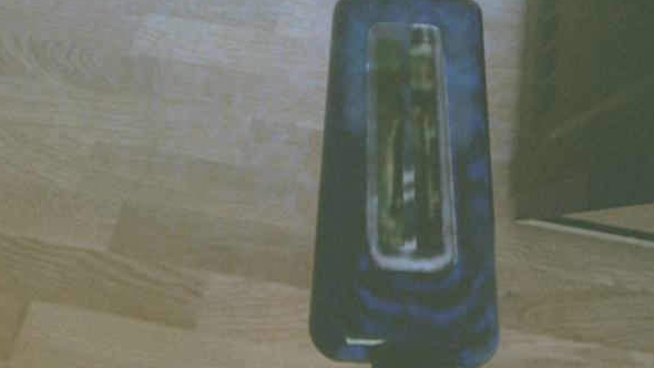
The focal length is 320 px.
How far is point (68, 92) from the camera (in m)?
0.344
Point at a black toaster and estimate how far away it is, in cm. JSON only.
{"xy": [376, 300], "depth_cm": 14.7}
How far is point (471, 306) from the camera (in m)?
0.146
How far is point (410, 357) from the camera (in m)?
0.143
